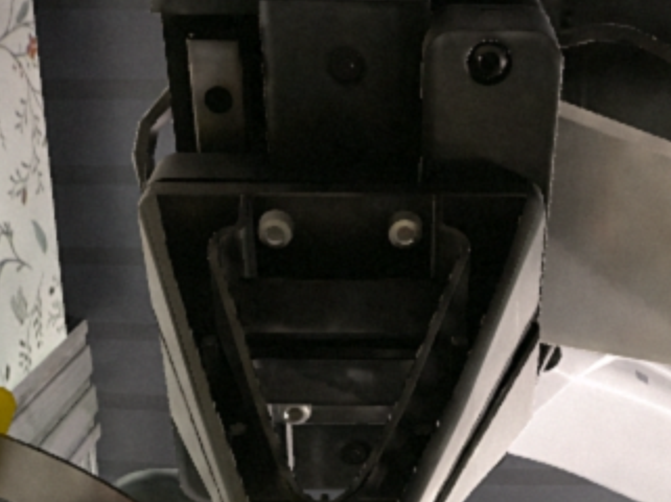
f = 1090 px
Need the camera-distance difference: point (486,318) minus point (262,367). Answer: -0.9 inches
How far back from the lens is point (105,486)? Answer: 4.8 inches
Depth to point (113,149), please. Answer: 29.8 inches
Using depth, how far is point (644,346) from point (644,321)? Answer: 0.2 inches
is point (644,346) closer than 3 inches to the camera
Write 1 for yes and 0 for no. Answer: 0
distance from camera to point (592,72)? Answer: 10.0 inches
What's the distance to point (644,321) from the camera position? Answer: 8.2 inches
